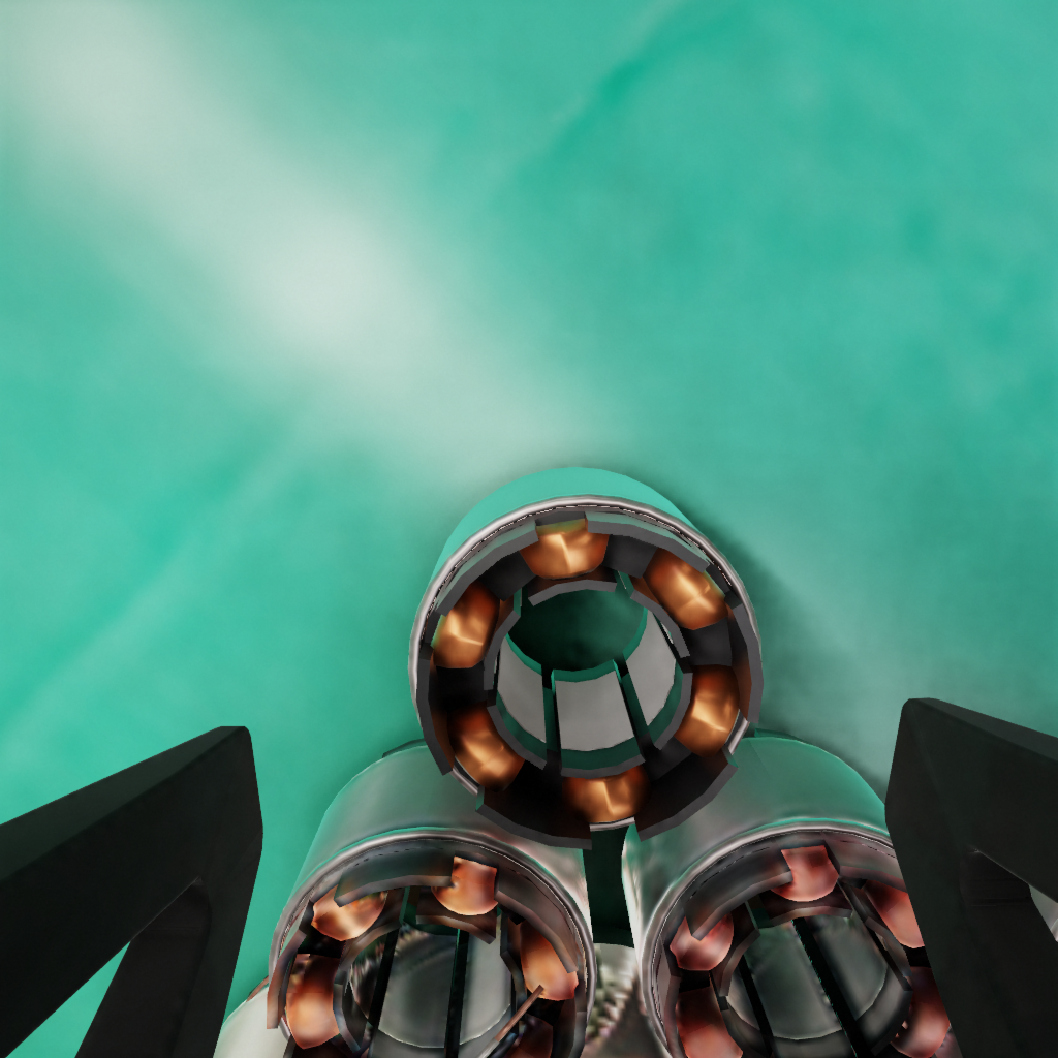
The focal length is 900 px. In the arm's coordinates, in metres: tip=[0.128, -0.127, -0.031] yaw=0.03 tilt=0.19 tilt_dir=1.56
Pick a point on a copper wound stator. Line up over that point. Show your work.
Copper wound stator: at (561, 780)
Going straight down, the gripper lands at: (553, 603)
Error right in the image ~ 0.000 m
Error up in the image ~ -0.015 m
Image right, in the arm's axes = (cos(yaw), sin(yaw)) = (cos(0.03), sin(0.03)) = (1.000, 0.030)
Image up, in the arm's axes = (-sin(yaw), cos(yaw)) = (-0.030, 1.000)
Move = error right * image right + error up * image up = 0.000 * (1.000, 0.030) + (-0.015) * (-0.030, 1.000) = (0.000, -0.015) m
Goal = tip + move = (0.128, -0.127) + (0.000, -0.015) = (0.128, -0.142) m
Distance to move = sqrt(0.000**2 + (-0.015)**2) = 0.015 m
Lined up before moving (within 0.02 m)? 0.015 < 0.02, so yes
